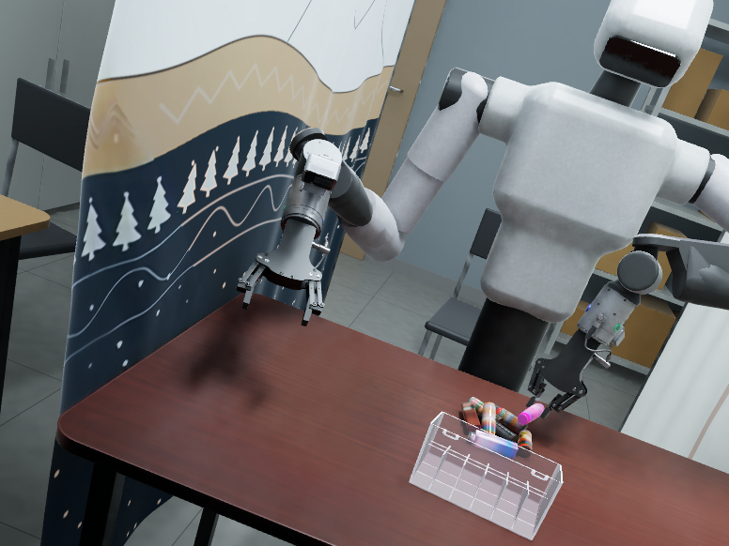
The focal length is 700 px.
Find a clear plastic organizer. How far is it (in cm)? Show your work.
Location: (509, 503)
Edges: (421, 446), (551, 505)
Span in the image = √((551 − 421)² + (505 − 446)²) = 143 px
True span ≈ 17.4 cm
Depth = focal length × true span / span in the image = 700 × 17.4 / 143 = 85.2 cm
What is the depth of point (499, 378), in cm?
132.1
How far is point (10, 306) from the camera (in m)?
1.389
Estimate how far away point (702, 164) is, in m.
1.144
